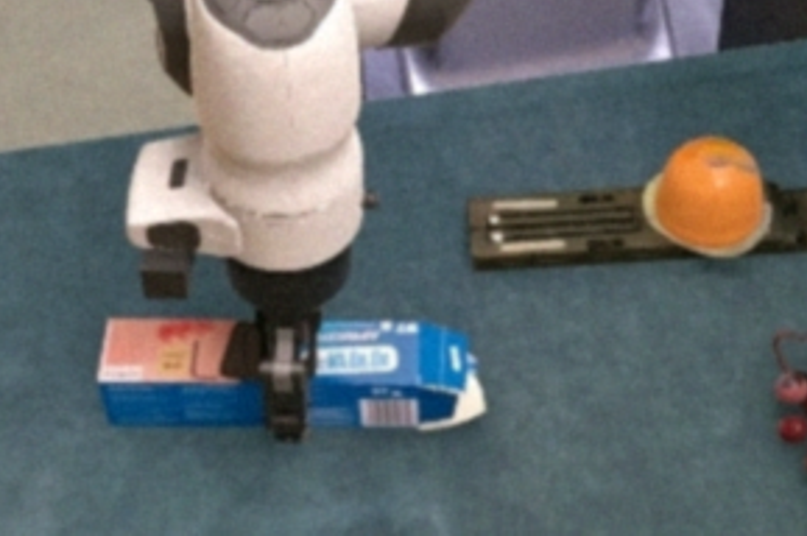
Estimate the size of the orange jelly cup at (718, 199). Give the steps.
True size ≈ 8.1 cm
Edges: (661, 171), (767, 224)
Size in the image = √((767 − 661)² + (224 − 171)²) = 119 px
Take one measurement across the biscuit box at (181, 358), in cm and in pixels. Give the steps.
True size ≈ 6.7 cm
Edges: (181, 321), (181, 427)
Size in the image = 427 − 321 = 106 px
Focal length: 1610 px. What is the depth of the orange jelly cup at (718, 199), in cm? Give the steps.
Depth = focal length × true size / size in the image = 1610 × 8.1 / 119 = 109.6 cm
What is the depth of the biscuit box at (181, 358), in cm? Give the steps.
Depth = focal length × true size / size in the image = 1610 × 6.7 / 106 = 101.8 cm
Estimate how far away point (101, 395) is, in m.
1.021
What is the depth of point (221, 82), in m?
0.795
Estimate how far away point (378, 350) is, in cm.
100.5
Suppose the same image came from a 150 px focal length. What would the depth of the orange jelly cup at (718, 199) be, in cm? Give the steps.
Depth = focal length × true size / size in the image = 150 × 8.1 / 119 = 10.2 cm
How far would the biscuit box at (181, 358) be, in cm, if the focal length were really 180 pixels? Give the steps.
Depth = focal length × true size / size in the image = 180 × 6.7 / 106 = 11.4 cm
